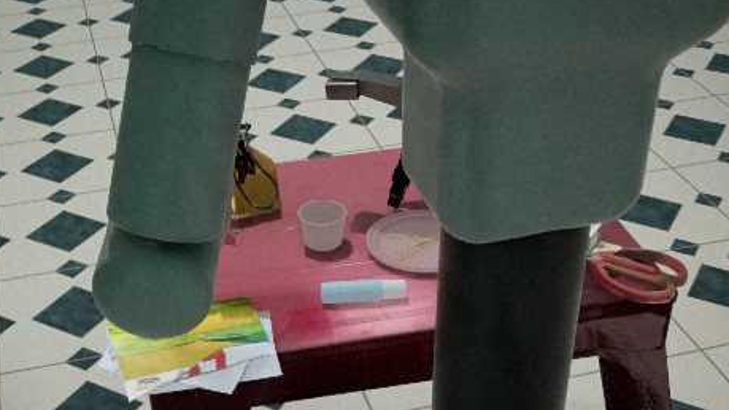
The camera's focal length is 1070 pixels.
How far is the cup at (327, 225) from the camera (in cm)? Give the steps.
True size ≈ 5.5 cm
Opposite edges: (302, 225), (343, 225)
Apparent size = 343 - 302 = 41 px
Distance from the camera = focal length · true size / apparent size = 1070 · 5.5 / 41 = 143.5 cm
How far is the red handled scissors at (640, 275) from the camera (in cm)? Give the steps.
True size ≈ 11.2 cm
Opposite edges: (595, 275), (687, 275)
Apparent size = 687 - 595 = 92 px
Distance from the camera = focal length · true size / apparent size = 1070 · 11.2 / 92 = 130.3 cm
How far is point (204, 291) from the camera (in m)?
0.756
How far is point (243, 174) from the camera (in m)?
1.257
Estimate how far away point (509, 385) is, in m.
0.965
